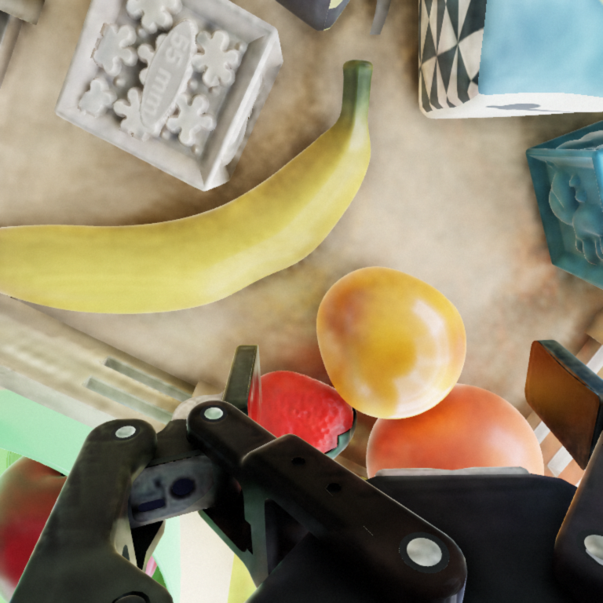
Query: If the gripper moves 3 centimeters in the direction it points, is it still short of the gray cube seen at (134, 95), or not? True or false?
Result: False.
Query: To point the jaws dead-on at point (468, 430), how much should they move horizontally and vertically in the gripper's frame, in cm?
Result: Right 3.5 centimeters, then down 3.8 centimeters.
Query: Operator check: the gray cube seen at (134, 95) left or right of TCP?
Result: Left.
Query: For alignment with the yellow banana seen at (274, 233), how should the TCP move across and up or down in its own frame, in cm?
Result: Left 4.0 centimeters, then up 3.5 centimeters.
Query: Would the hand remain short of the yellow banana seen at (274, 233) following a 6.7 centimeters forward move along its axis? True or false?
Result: False.
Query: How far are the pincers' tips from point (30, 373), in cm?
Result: Roughly 13.7 centimeters.
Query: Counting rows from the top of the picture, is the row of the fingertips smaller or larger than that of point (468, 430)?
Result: Smaller.
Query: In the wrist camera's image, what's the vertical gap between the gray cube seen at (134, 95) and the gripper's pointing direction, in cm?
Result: Up 8.2 centimeters.
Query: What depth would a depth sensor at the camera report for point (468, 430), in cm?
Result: Roughly 19.4 centimeters.
